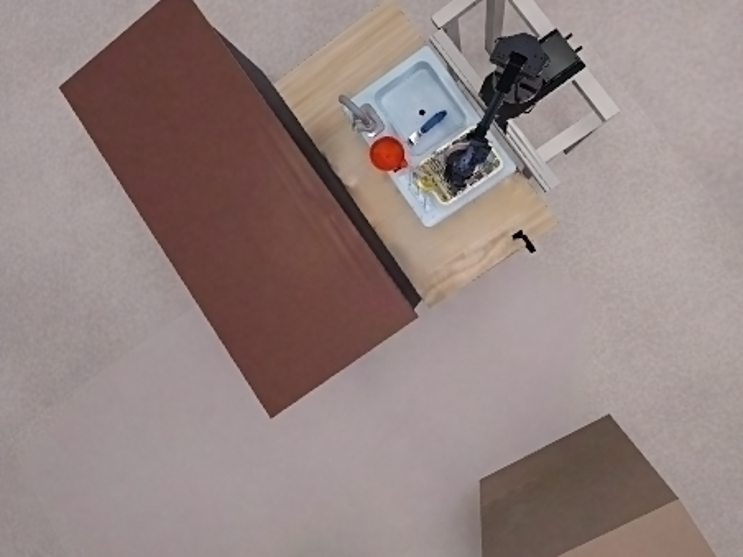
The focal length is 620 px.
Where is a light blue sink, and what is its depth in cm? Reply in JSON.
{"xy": [426, 92], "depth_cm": 165.8}
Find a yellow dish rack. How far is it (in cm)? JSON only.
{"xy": [433, 181], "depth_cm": 162.0}
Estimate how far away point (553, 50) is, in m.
1.534
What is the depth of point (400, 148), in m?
1.608
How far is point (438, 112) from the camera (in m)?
1.649
